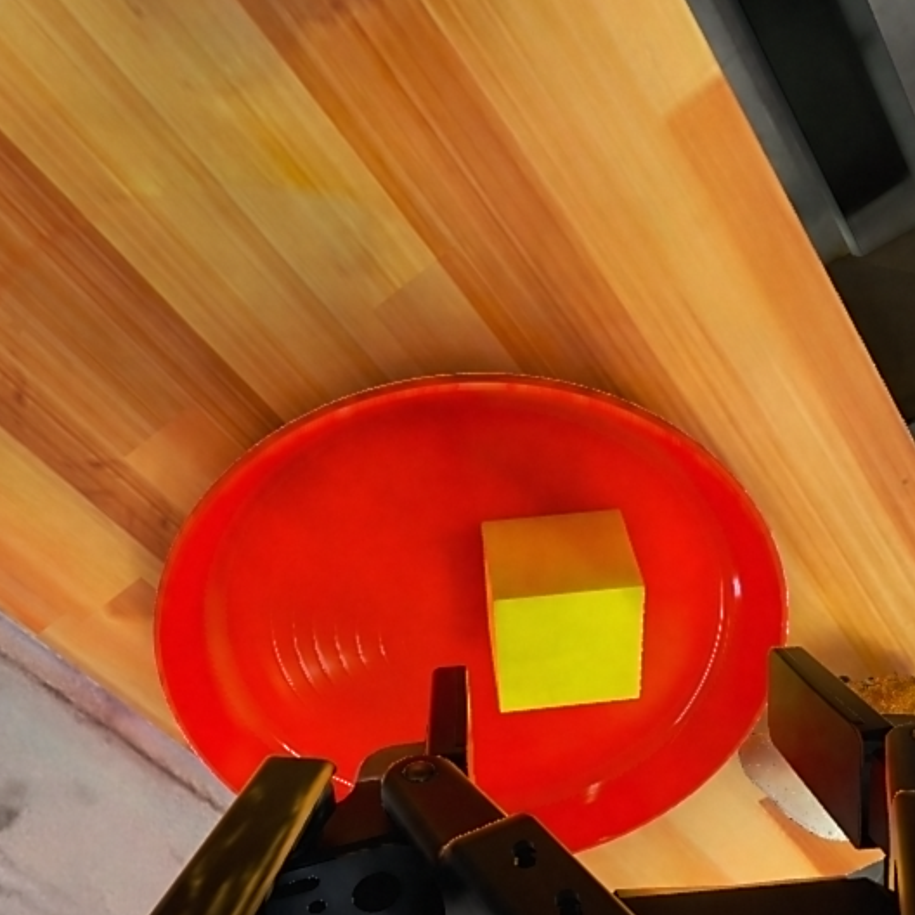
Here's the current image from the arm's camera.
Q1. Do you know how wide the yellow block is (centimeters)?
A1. Maybe 4.1 centimeters.

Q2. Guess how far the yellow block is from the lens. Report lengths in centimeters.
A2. It's about 19.9 centimeters away.

